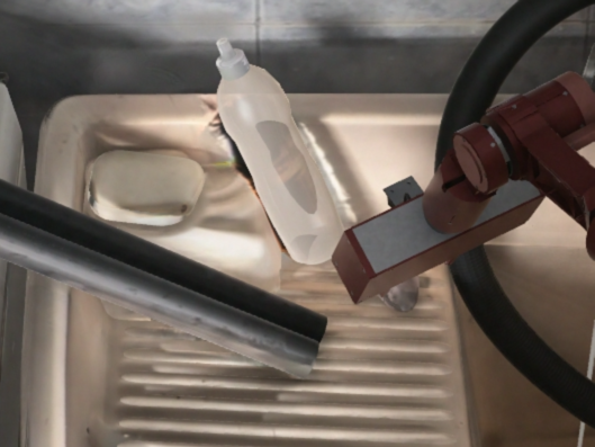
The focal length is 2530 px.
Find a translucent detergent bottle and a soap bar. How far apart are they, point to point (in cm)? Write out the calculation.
Translucent detergent bottle: at (314, 228), depth ≈ 218.3 cm
Soap bar: at (160, 190), depth ≈ 215.7 cm
Difference in the image plane ≈ 13.6 cm
Depth difference = 218.3 − 215.7 = 2.6 cm
Total distance = √(difference in the image plane² + depth difference²) = √(13.6² + 2.6²) = 13.8 cm
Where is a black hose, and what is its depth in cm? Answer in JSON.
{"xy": [480, 275], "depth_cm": 221.1}
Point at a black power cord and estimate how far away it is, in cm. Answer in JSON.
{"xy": [2, 74], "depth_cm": 218.9}
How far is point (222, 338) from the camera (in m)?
2.091
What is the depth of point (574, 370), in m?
2.294
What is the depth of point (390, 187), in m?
2.075
